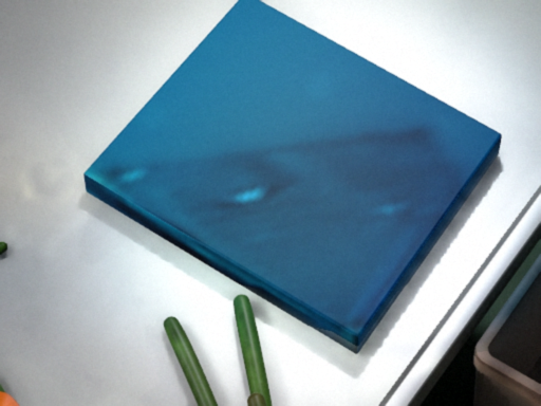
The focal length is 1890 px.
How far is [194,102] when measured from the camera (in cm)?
239.6

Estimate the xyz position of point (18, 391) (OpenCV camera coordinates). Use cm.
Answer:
(-29.4, 22.0, 221.2)

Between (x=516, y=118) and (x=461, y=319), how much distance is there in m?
0.319

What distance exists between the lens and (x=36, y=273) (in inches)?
90.57

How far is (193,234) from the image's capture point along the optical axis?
2285 millimetres

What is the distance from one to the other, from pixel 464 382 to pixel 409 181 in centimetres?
87.6

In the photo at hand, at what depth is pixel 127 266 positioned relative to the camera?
90.79 inches

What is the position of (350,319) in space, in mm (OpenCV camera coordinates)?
(93, 137, 2217)

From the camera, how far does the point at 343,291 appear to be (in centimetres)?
223.9

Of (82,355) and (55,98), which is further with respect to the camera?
(55,98)

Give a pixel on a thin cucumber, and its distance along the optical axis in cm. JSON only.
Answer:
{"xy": [255, 372], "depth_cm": 219.9}

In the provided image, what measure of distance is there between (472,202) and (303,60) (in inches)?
11.27

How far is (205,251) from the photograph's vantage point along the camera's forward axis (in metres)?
2.283

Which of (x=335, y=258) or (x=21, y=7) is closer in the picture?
(x=335, y=258)

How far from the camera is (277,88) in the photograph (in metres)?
2.407

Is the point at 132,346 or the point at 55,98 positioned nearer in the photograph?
the point at 132,346

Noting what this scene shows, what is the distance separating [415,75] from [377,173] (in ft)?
0.646

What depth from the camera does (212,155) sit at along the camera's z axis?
234.9cm

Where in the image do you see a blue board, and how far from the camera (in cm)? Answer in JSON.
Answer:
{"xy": [281, 112], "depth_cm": 238.6}
